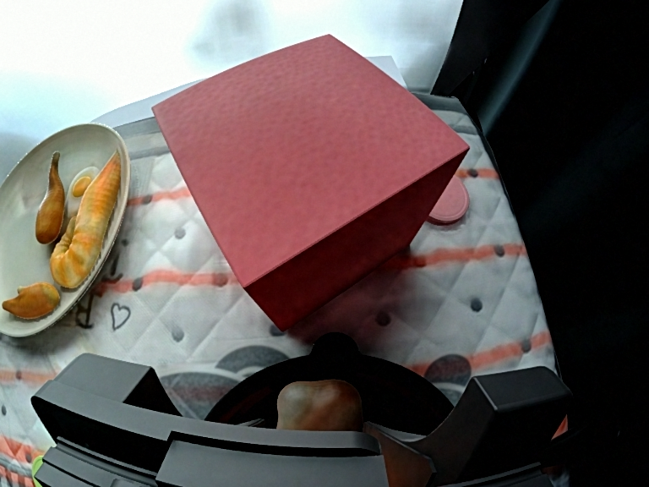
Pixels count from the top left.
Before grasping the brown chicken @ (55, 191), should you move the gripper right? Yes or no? no
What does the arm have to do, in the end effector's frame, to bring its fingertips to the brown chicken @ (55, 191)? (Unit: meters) Go 0.220 m left, 0.117 m up and 0.088 m forward.
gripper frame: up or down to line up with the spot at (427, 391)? In the tool frame, the vertical direction toward the spot at (427, 391) is up.
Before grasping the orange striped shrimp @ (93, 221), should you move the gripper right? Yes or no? no
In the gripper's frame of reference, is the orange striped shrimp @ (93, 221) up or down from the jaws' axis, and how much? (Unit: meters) It's 0.093 m up.
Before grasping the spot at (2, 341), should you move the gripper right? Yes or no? no
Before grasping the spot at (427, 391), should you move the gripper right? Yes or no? yes
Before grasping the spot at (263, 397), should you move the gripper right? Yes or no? no
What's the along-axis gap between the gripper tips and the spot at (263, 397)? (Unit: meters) About 0.018 m, forward only.
